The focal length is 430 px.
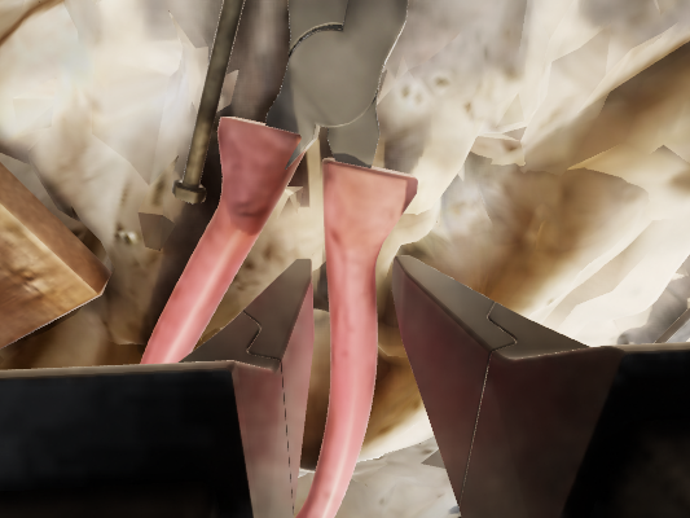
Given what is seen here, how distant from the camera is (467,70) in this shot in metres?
0.115

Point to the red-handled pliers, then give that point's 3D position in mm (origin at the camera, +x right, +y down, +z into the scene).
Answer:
(335, 55), at (-2, -44, 93)

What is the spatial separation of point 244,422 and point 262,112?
0.092 m

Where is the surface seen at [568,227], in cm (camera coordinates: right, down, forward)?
(5.9, -0.8, 11.8)

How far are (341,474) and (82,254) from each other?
9.5 cm

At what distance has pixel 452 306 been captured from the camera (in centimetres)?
8.0

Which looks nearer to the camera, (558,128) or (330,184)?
(330,184)

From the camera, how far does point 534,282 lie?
0.116 m

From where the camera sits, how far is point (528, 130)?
0.421 feet

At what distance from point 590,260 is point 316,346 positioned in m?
0.089

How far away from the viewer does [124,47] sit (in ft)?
0.336

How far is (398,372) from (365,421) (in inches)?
0.69

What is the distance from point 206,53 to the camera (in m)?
0.107

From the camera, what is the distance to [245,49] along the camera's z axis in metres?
0.106

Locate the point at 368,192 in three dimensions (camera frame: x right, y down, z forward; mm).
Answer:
(5, -15, 100)

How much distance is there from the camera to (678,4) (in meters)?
0.109

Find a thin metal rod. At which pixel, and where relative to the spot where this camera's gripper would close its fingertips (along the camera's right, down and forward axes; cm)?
(198, 193), offset (-4.0, -2.2, -0.3)
